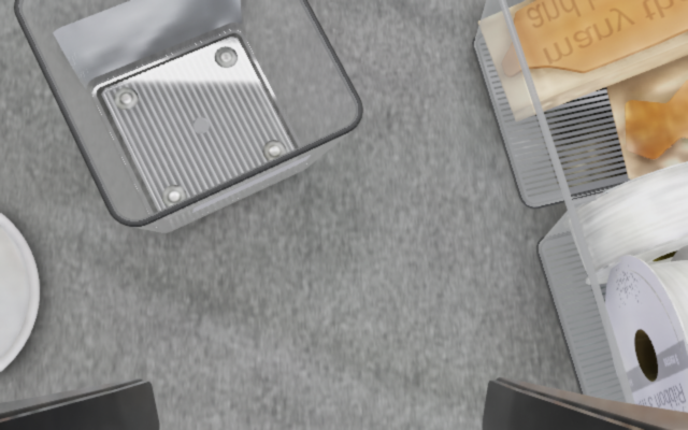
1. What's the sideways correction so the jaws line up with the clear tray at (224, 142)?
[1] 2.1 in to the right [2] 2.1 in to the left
2
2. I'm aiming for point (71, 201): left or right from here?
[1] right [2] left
2
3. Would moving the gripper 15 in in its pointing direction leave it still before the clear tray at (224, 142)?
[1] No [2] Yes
1
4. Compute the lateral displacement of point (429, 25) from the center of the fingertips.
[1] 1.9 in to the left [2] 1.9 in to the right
2
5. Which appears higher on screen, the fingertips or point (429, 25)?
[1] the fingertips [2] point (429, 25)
2
